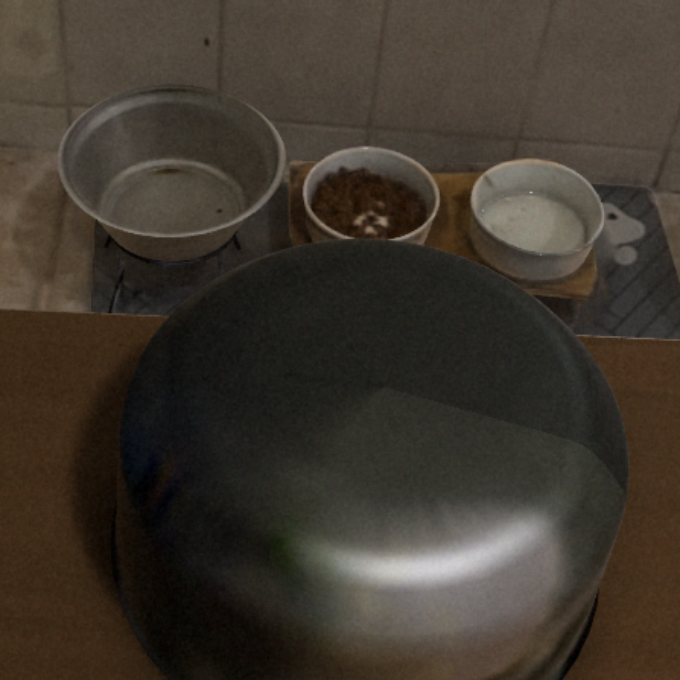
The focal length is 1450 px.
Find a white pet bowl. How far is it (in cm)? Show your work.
Location: (560, 224)
Endpoints: (471, 219), (603, 219)
Size in pixels = 603 - 471 = 132 px
Physical size ≈ 12.6 cm
Distance = focal length × physical size / size in pixels = 1450 × 12.6 / 132 = 138.4 cm
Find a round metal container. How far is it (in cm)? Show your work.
Location: (423, 533)
Endpoints: (119, 439), (608, 561)
Size in pixels = √((608 - 119)² + (561 - 439)²) = 504 px
Physical size ≈ 10.9 cm
Distance = focal length × physical size / size in pixels = 1450 × 10.9 / 504 = 31.4 cm
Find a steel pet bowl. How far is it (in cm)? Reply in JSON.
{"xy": [120, 165], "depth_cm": 134.6}
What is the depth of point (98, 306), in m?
1.412
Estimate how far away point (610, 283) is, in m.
1.474
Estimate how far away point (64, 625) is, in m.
0.345
